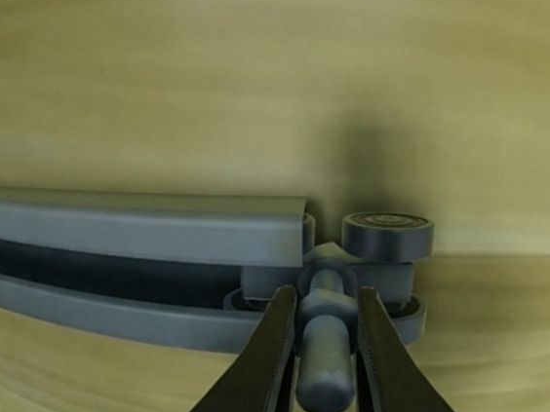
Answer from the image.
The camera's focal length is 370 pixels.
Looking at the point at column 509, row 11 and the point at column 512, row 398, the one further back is the point at column 512, row 398.
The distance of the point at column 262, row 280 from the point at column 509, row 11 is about 165 mm.
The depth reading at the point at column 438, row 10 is 136 mm.
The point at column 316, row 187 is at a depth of 156 mm.
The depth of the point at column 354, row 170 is 153 mm.
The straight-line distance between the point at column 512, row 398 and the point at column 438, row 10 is 215 mm.
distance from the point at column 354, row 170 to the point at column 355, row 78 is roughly 40 mm
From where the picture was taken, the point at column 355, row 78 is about 146 mm away.
